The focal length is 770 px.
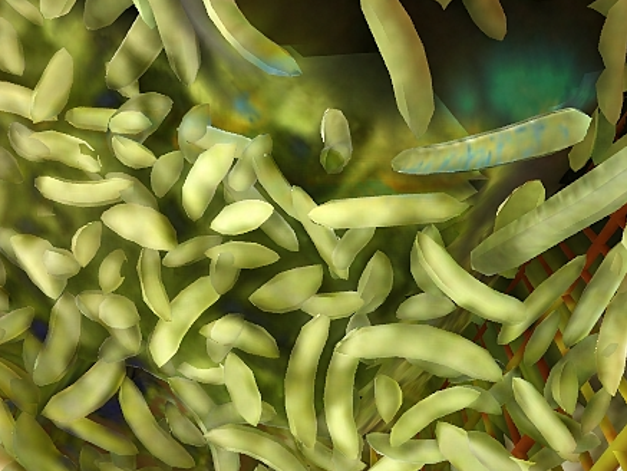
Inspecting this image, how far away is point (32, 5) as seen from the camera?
1.040ft

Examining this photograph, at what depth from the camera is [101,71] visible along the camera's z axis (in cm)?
30.8

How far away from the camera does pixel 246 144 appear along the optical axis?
0.27 m

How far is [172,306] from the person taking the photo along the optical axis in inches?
11.17

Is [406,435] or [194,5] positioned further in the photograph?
[406,435]

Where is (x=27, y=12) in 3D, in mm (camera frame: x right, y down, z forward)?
(-108, -84, 318)

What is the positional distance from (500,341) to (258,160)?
101mm

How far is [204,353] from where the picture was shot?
0.962ft

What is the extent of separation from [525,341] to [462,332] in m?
0.07

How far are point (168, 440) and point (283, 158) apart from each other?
130mm

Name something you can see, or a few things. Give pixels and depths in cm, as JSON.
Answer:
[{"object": "pods", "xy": [101, 155], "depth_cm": 30.8}]

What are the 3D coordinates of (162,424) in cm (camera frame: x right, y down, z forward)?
(-6.2, 7.9, 32.4)

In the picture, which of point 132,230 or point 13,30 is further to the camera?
point 13,30

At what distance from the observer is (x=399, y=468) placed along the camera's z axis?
0.947ft

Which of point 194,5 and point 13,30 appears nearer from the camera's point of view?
point 194,5

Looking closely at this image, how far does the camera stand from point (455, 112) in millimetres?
232

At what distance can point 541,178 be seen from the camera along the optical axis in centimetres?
32.3

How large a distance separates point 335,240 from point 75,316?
0.390 ft
